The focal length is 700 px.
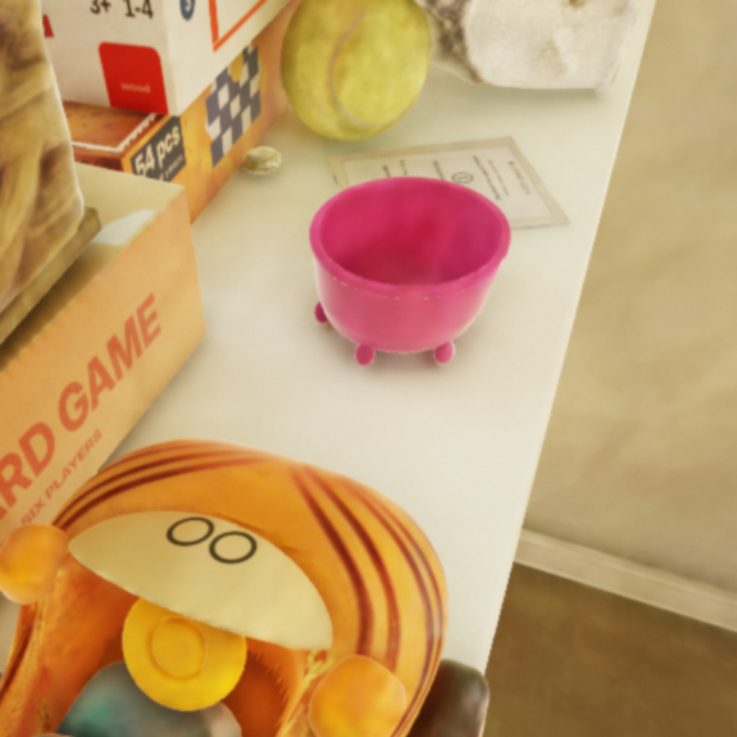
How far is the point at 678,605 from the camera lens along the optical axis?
135.5 centimetres

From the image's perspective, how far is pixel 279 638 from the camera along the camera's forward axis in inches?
3.71

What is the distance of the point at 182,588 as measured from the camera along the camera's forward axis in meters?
0.095

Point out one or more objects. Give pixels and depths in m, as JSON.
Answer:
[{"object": "pink cup", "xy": [429, 244], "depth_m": 0.254}, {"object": "yellow-green ball", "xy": [382, 72], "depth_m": 0.293}]

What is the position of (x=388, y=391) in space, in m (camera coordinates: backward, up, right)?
(-0.224, -0.009, 0.004)

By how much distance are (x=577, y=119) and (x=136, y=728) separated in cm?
31.9

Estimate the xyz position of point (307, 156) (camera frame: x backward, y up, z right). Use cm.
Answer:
(-32.3, 8.9, -3.1)

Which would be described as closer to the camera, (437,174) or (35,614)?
(35,614)

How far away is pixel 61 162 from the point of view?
0.150 meters

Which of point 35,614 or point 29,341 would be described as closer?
point 35,614

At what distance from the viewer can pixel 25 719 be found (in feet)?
0.324

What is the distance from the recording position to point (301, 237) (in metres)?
0.280

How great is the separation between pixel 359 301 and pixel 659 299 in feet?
2.796

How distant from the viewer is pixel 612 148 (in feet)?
1.088

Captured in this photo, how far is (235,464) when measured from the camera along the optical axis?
0.131 m

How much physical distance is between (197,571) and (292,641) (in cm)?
1.8

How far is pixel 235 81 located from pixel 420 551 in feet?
0.765
